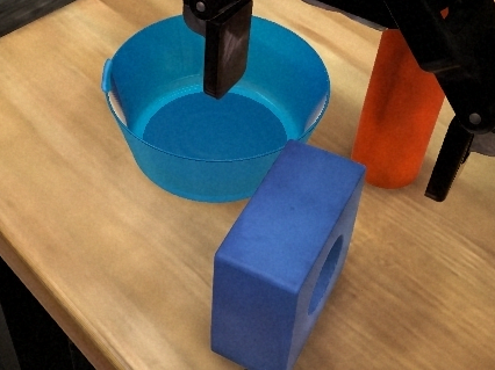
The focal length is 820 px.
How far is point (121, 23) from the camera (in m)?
0.548
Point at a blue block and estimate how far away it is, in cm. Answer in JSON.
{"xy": [294, 273], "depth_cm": 31.4}
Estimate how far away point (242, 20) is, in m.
0.307
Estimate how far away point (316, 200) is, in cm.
33.9
